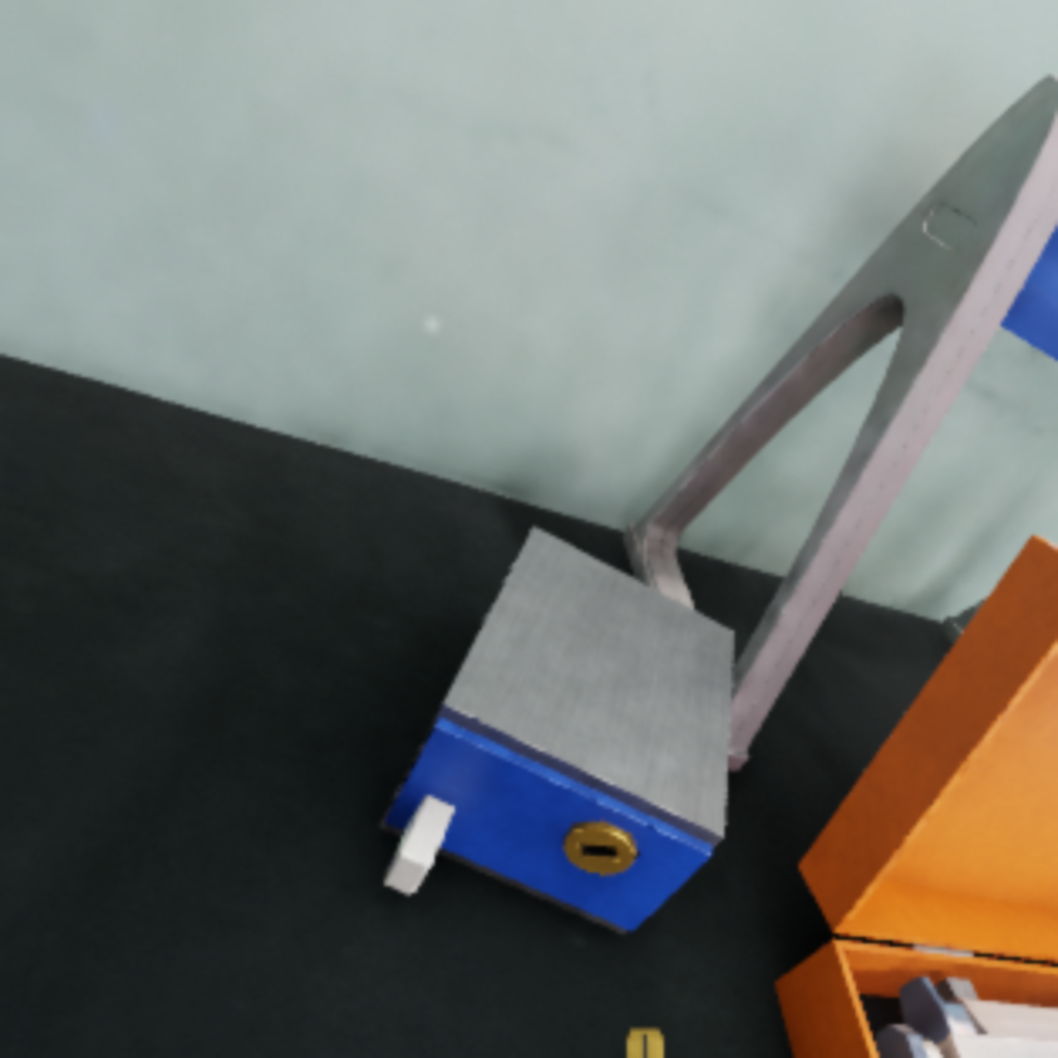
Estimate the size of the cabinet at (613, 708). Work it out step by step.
True size ≈ 12.0 cm
Edge pixels: (520, 889), (670, 598)
Size in the image = √((670 - 520)² + (889 - 598)²) = 327 px
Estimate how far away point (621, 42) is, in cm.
29.8
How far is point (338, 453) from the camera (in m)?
0.38
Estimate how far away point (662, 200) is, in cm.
34.3
